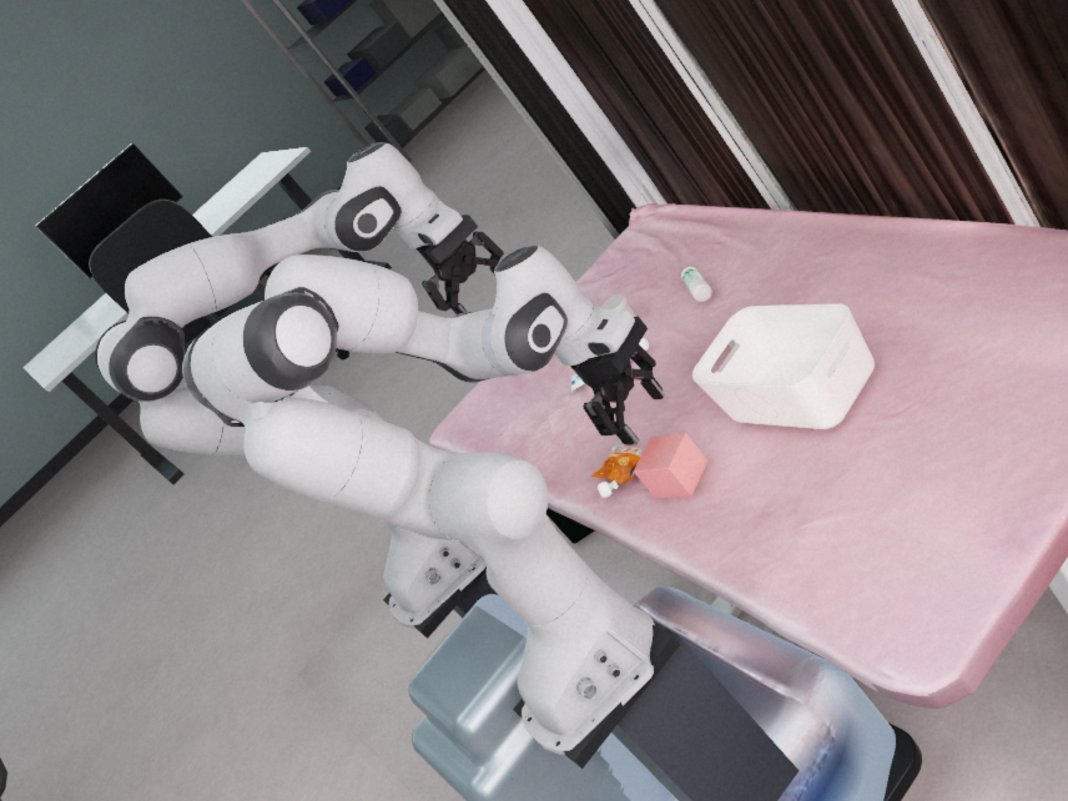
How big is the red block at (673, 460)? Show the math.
Real span ≈ 11.4 cm
Edges: (655, 497), (687, 434)
Span in the image = √((687 - 655)² + (497 - 434)²) = 71 px
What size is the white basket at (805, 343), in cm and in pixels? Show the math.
Real span ≈ 27.9 cm
Edges: (695, 366), (874, 366)
Span in the image = 874 - 695 = 179 px
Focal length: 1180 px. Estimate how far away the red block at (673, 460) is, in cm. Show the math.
Distance from the camera = focal length · real span / span in the image = 1180 · 11.4 / 71 = 189.5 cm
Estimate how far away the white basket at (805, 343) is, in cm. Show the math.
Distance from the camera = focal length · real span / span in the image = 1180 · 27.9 / 179 = 183.9 cm
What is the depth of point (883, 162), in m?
2.107
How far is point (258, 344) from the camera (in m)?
1.237
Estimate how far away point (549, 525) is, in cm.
149.7
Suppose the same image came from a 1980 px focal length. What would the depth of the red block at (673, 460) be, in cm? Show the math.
Distance from the camera = focal length · real span / span in the image = 1980 · 11.4 / 71 = 317.9 cm
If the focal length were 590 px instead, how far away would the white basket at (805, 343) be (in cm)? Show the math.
Distance from the camera = focal length · real span / span in the image = 590 · 27.9 / 179 = 92.0 cm
